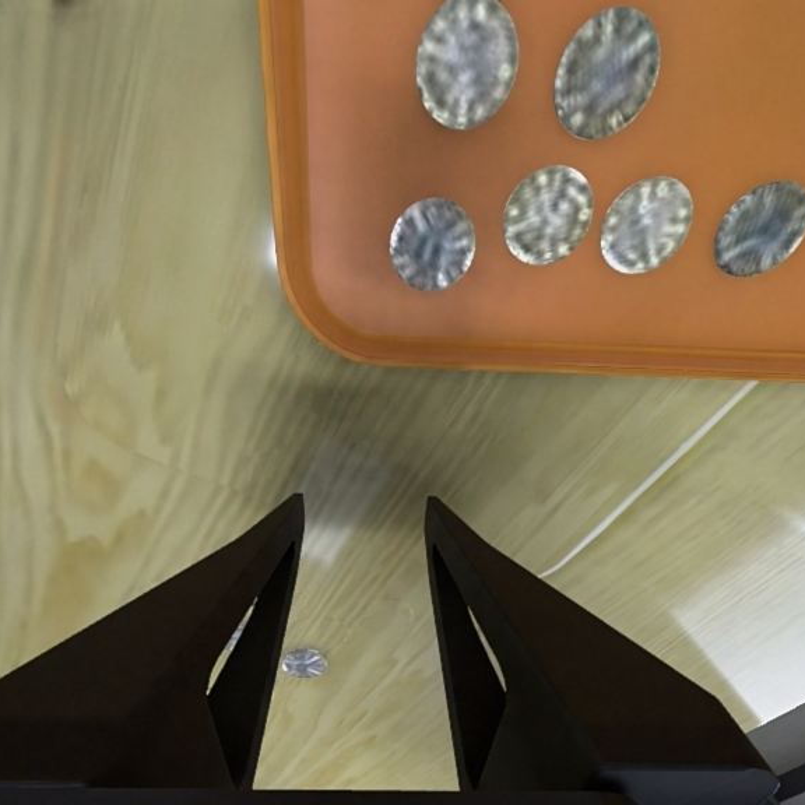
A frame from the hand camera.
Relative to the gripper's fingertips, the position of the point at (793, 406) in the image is higher.
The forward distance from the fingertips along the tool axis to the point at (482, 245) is 2.4 centimetres.
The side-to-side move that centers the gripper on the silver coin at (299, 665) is 3.9 centimetres left.
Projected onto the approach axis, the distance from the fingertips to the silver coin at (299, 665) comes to 2.5 centimetres.
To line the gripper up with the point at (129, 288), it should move 7.5 centimetres left and 6.8 centimetres up.
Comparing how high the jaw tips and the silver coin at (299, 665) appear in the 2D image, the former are higher.
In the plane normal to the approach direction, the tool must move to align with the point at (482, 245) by 3.6 centimetres right and 8.0 centimetres up.
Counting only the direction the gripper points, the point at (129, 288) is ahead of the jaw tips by 2.6 centimetres.
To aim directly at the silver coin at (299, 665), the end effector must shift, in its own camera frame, down.
